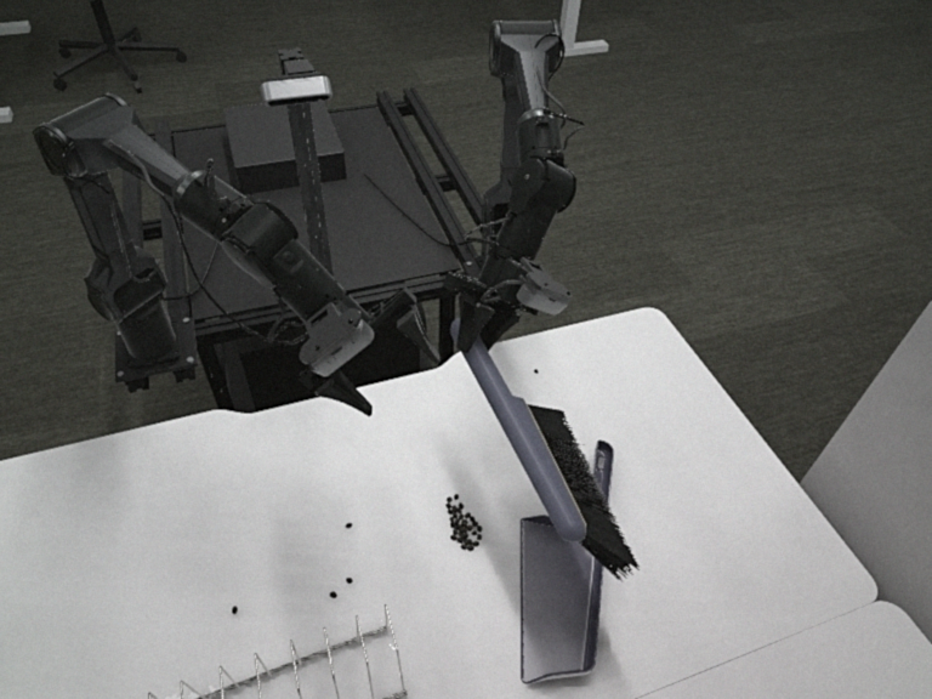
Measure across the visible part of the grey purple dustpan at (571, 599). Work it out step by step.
Real span ≈ 10.3 cm
Edges: (520, 599), (600, 599)
Apparent span = 600 − 520 = 80 px
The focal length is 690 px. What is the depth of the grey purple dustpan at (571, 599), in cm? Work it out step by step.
Depth = focal length × real span ÷ apparent span = 690 × 10.3 ÷ 80 = 88.8 cm
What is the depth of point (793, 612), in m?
0.897
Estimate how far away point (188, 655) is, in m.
0.832
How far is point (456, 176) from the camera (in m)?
1.507
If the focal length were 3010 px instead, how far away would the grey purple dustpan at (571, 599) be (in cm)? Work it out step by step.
Depth = focal length × real span ÷ apparent span = 3010 × 10.3 ÷ 80 = 387.5 cm
